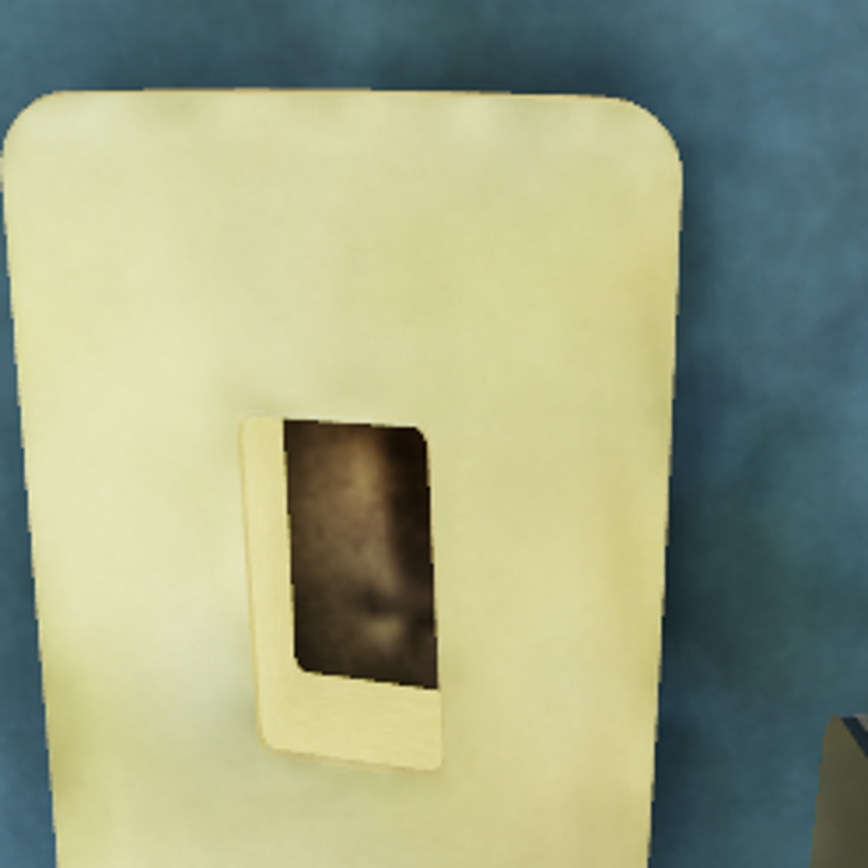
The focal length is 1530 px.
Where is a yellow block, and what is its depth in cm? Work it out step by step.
Location: (288, 729)
Edge pixels: (32, 555), (664, 575)
Apparent size = √((664 - 32)² + (575 - 555)²) = 632 px
Real size ≈ 6.9 cm
Depth = focal length · real size / apparent size = 1530 · 6.9 / 632 = 16.7 cm
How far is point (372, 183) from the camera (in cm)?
15.3
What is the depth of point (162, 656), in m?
0.17
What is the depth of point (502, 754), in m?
0.17
